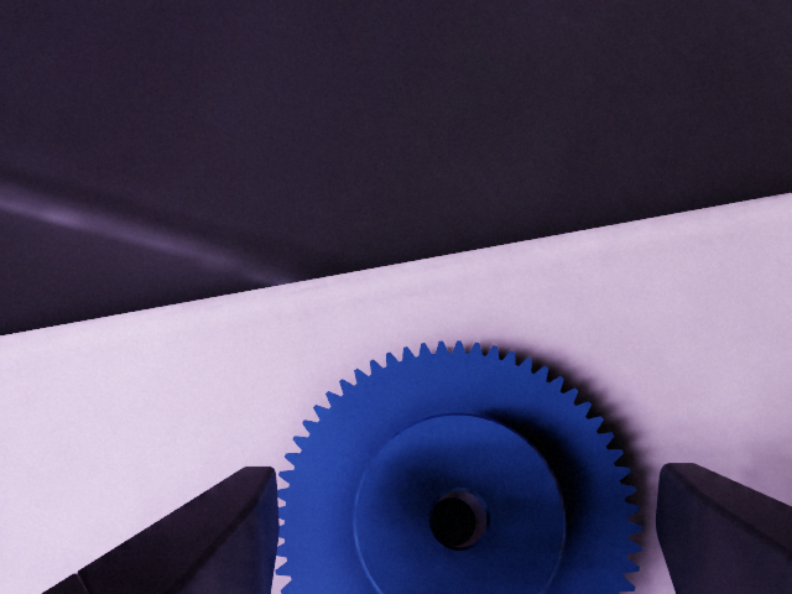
Operator: how far left-right is pixel <598, 525> relative to the hand
Use inches. No need to be exact. Count left as positive.
Robot: -1
Operator: Along the gripper's forward direction, how far do the fingertips have left to pixel <594, 165>? Use inches. No need to be exact.
Robot: 3
Operator: How far forward, along the gripper's axis, is pixel <340, 538> from the tips of the jaws? Use inches. No need to be exact.
Robot: 1
Operator: Relative to where the hand is now, is the blue round disc at <552, 451> left or right?
Robot: right
Operator: Should the TCP slide left or right to align with pixel <594, 165>?
Robot: right
